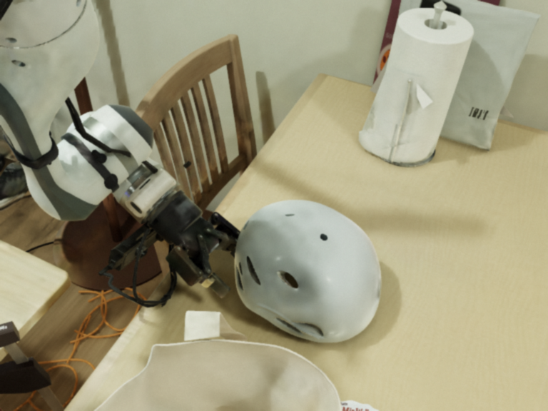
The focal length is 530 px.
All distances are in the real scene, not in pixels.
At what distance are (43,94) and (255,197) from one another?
54.8 cm

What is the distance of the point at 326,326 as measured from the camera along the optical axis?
2.550 ft

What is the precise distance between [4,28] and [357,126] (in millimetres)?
870

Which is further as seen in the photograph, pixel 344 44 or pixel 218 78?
pixel 218 78

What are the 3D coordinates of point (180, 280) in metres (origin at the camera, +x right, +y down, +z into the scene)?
(-0.159, 0.127, 0.900)

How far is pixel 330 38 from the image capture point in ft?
4.323

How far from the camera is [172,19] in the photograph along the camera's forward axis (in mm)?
1465

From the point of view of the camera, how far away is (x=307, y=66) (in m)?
1.392

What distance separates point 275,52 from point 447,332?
0.864m

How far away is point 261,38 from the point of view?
4.569 ft

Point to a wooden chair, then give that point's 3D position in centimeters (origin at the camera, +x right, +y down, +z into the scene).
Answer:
(183,74), at (-20.1, -29.2, 118.8)

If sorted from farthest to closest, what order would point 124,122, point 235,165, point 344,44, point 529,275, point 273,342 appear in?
point 235,165 > point 344,44 > point 529,275 > point 273,342 > point 124,122

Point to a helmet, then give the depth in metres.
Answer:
(329, 252), 0.775 metres

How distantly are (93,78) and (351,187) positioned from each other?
41.81 inches

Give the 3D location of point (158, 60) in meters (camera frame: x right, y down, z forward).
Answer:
(-0.341, -0.430, 1.579)

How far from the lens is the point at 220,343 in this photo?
1.447 ft

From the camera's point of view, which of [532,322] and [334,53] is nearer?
[532,322]

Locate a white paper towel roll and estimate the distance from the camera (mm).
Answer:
[439,65], 967 mm

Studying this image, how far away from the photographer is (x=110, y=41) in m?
1.605

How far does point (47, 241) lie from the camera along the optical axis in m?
1.944
